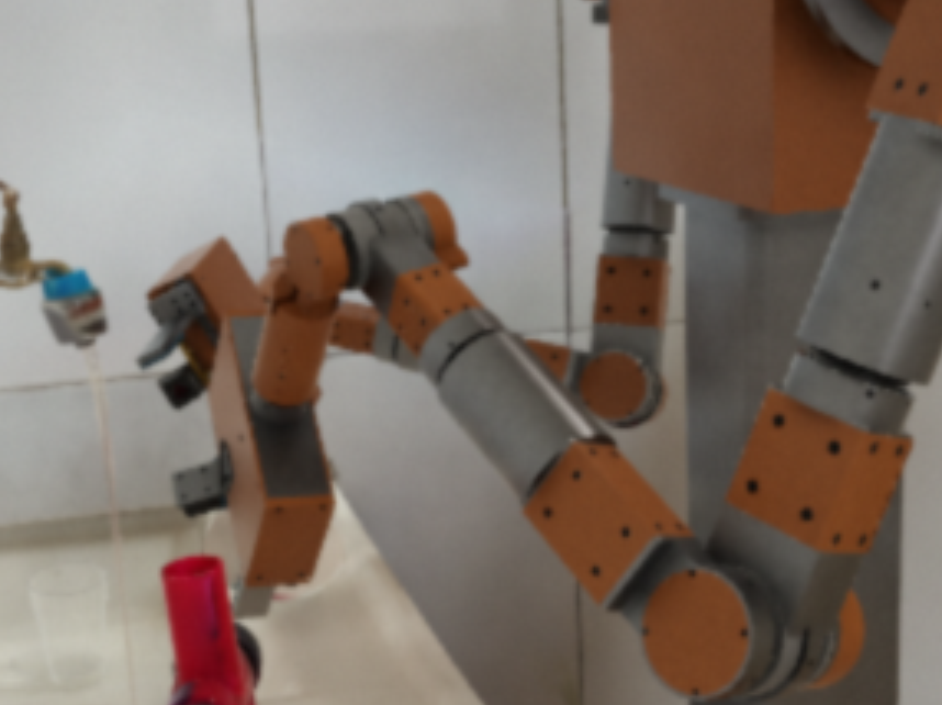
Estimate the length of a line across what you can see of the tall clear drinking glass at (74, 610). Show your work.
Physical size ~ 11.1 cm
Opposite edges: (62, 563), (92, 681)
Apparent size = sqrt((92 - 62)**2 + (681 - 563)**2) = 122 px
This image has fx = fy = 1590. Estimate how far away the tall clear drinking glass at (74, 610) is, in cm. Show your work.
Distance = focal length * physical size / apparent size = 1590 * 11.1 / 122 = 144.7 cm
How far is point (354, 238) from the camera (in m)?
0.892
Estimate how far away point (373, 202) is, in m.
0.911
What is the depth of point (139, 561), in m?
1.583
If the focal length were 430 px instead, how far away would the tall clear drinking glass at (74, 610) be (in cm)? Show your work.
Distance = focal length * physical size / apparent size = 430 * 11.1 / 122 = 39.1 cm
